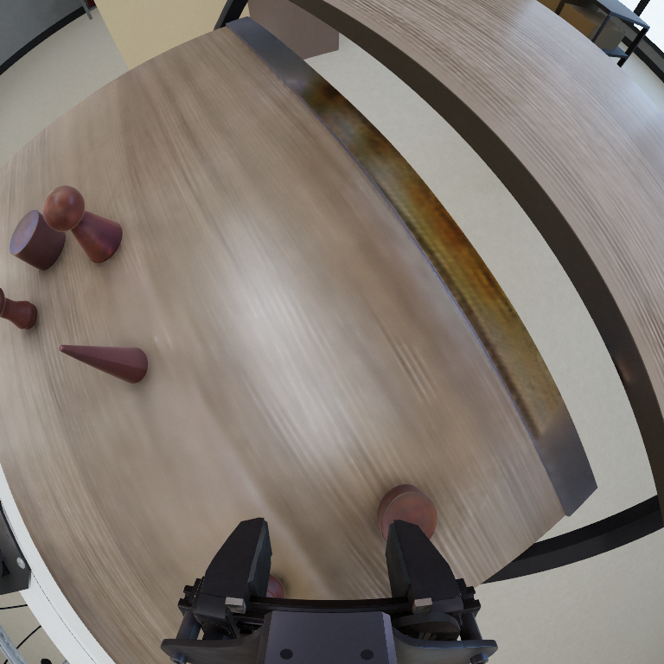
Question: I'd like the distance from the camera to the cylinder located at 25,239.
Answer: Somewhere near 0.182 meters.

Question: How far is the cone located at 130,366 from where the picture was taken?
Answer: 0.185 meters.

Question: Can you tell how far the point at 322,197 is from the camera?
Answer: It's about 0.231 meters away.

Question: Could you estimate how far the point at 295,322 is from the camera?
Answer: It's roughly 0.212 meters from the lens.

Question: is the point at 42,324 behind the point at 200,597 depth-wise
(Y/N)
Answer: Y

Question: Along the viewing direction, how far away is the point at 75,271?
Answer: I'd say 0.218 meters.

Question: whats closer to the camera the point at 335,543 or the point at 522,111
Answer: The point at 522,111 is in front.

